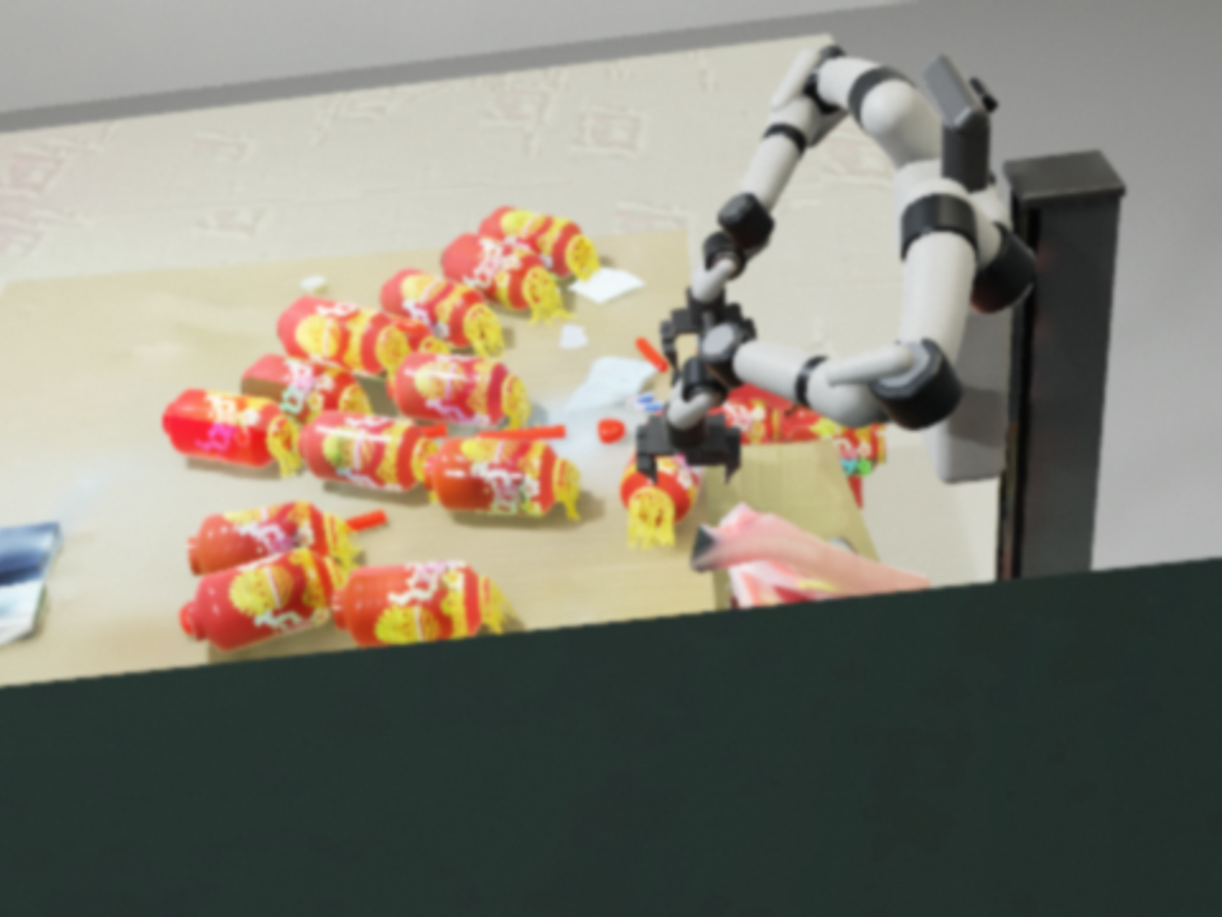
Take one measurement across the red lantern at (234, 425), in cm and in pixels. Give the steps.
True size ~ 10.7 cm
Edges: (226, 462), (241, 395)
Apparent size = sqrt((241 - 226)**2 + (462 - 395)**2) = 69 px
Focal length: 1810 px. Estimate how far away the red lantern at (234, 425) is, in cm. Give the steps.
Distance = focal length * true size / apparent size = 1810 * 10.7 / 69 = 280.7 cm
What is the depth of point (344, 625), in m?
2.410
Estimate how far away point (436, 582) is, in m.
2.373
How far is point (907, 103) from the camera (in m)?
2.362
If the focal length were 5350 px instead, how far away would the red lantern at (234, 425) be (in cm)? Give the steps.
Distance = focal length * true size / apparent size = 5350 * 10.7 / 69 = 829.6 cm
